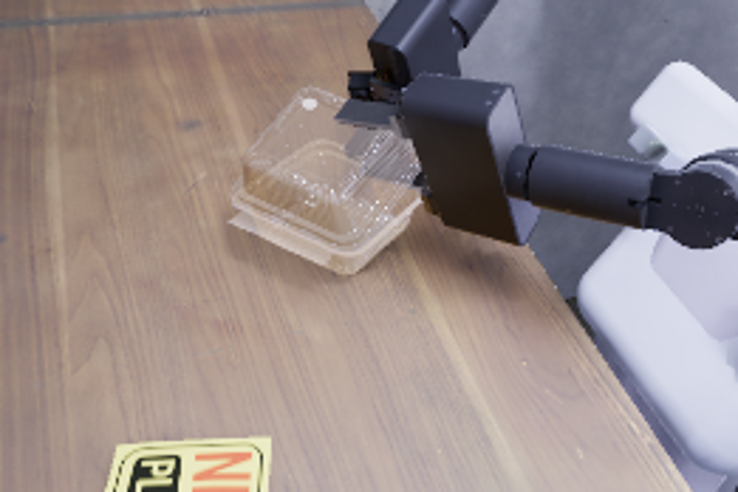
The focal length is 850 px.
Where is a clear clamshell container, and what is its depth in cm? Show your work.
Location: (312, 207)
Endpoints: (251, 142), (408, 223)
Apparent size = √((408 - 251)² + (223 - 142)²) = 177 px
Actual size ≈ 15.0 cm
Distance from the camera = focal length · actual size / apparent size = 850 · 15.0 / 177 = 72.0 cm
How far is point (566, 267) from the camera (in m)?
1.994
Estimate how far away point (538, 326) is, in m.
0.704
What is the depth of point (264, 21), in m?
1.083
